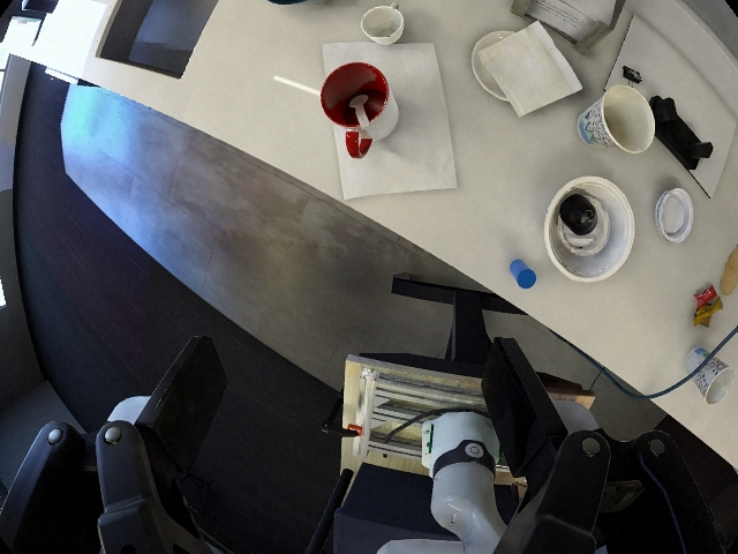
- Gripper needs to go left or right to reach the spot at (513, 216)? Tell me briefly.
- Right, no doubt.
- Please estimate the fingertips' distance from the spot at (434, 221). Tell me briefly.
- The spot at (434, 221) is 39.6 cm away.
- Would you say the spot at (456, 218) is left or right of the gripper? Tell me briefly.
- I'm going with right.
- How much more must the gripper move forward for its fingers to be level with the spot at (456, 218)? Tell me briefly.
- I'd say 36.9 cm.
